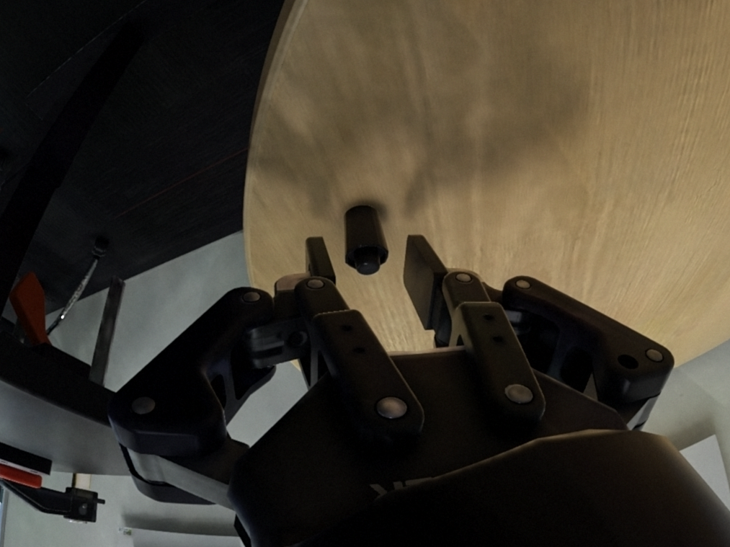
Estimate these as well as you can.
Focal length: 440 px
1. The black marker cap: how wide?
1.7 cm.
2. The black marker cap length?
3.1 cm.
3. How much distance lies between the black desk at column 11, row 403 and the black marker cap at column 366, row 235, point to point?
16.2 cm.
